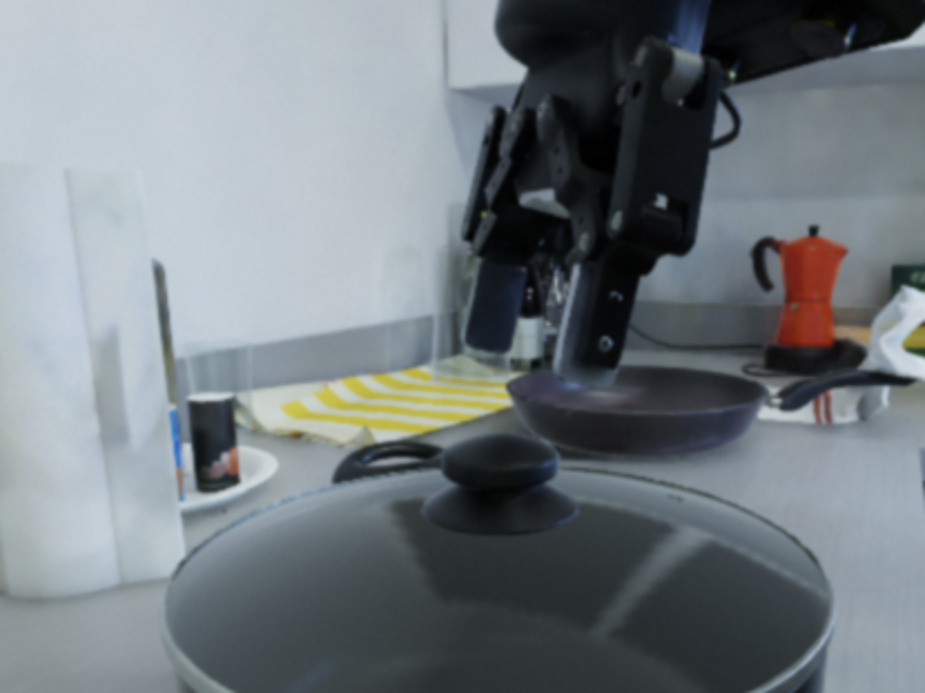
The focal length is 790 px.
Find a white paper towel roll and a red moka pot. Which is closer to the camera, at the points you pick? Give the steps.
White paper towel roll: at (72, 279), depth ~ 50.4 cm
Red moka pot: at (814, 286), depth ~ 135.3 cm
Compare the depths: 50.4 < 135.3
Closer: white paper towel roll
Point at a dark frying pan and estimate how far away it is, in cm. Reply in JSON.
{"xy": [576, 417], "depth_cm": 83.4}
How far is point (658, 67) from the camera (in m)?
0.23
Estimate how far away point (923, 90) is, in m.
1.39
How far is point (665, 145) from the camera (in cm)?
22.7
